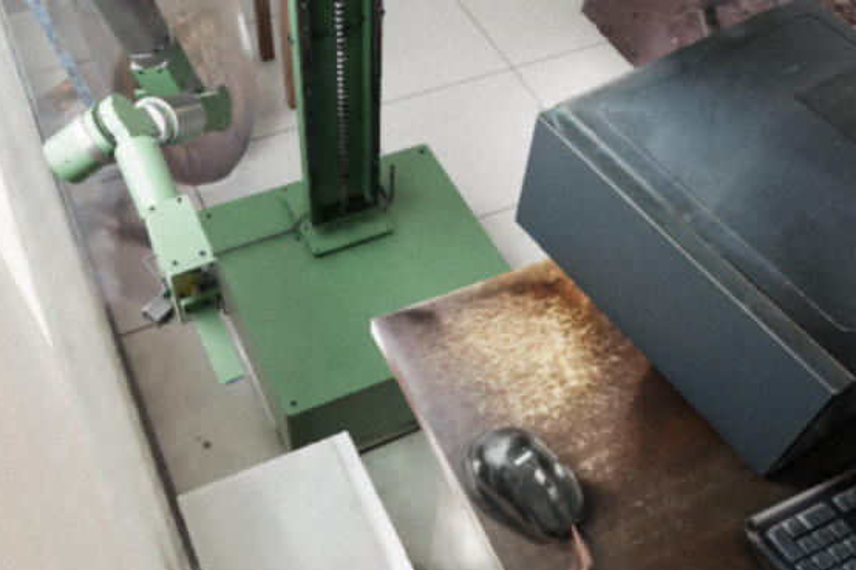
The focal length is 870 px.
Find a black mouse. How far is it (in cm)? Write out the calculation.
Location: (543, 499)
Opposite edges: (486, 434), (575, 523)
Span in pixels = √((575 − 486)² + (523 − 434)²) = 126 px
Physical span ≈ 12.1 cm
Depth = focal length × physical span ÷ span in pixels = 870 × 12.1 ÷ 126 = 83.5 cm
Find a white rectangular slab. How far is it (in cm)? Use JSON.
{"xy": [286, 522], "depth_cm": 115.1}
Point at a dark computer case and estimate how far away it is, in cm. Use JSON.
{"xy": [832, 159], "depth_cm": 91.1}
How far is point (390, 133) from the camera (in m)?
2.238
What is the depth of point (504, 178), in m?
2.165
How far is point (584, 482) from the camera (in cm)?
87.4
